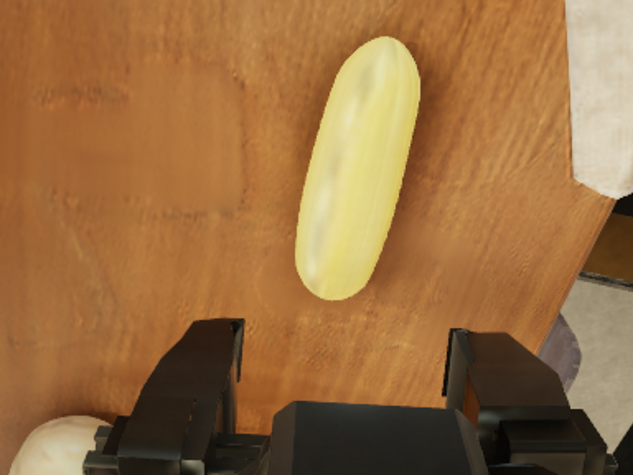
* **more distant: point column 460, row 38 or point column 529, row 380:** Point column 460, row 38.
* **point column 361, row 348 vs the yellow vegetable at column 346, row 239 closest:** The yellow vegetable at column 346, row 239.
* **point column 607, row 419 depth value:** 1.17m.
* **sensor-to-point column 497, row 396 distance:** 0.12m.
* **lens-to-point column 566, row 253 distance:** 0.24m.
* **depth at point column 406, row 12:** 0.20m.
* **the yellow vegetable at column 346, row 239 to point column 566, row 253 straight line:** 0.09m.
